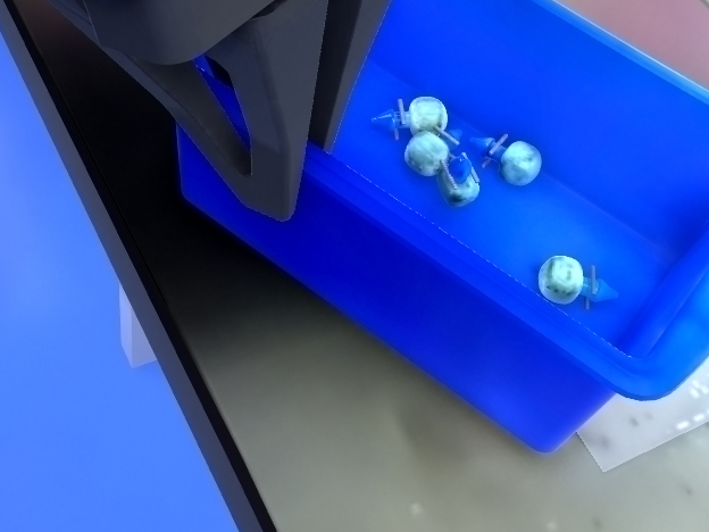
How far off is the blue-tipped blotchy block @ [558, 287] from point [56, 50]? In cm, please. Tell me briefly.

Around 17.2 centimetres.

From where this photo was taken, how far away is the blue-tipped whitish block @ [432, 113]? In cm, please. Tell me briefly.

30.3 centimetres, roughly.

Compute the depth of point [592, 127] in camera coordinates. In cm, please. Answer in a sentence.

It's about 28.9 centimetres away.

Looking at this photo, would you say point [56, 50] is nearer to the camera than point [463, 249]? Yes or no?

No.

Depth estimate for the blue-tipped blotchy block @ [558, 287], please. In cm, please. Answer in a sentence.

The depth is 27.4 centimetres.

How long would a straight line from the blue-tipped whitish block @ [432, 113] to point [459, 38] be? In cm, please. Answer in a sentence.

That's roughly 2.4 centimetres.

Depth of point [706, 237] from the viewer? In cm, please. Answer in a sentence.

It's 27.6 centimetres away.

